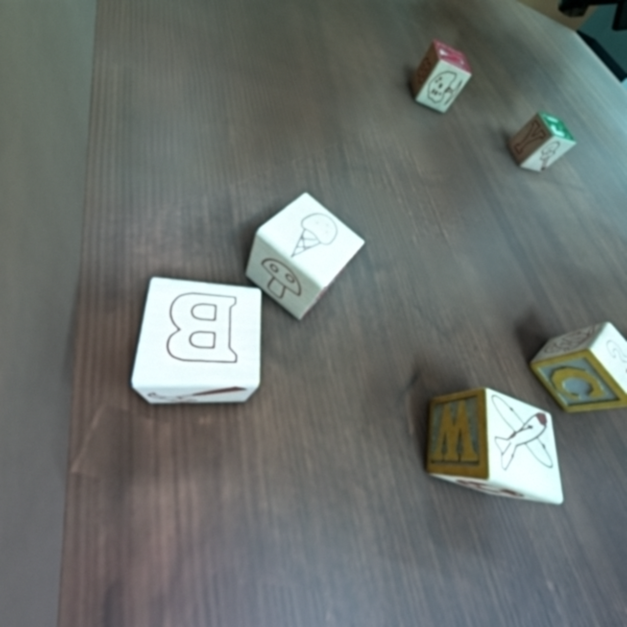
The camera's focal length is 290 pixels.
Estimate the extra distance from the camera to the cube @ 447,63 compared with the surface at 199,186.
82 mm
Find the distance between the surface at 425,103 and the camera.
239 mm
whats closer to the camera the surface at 399,410 or the surface at 11,252
the surface at 11,252
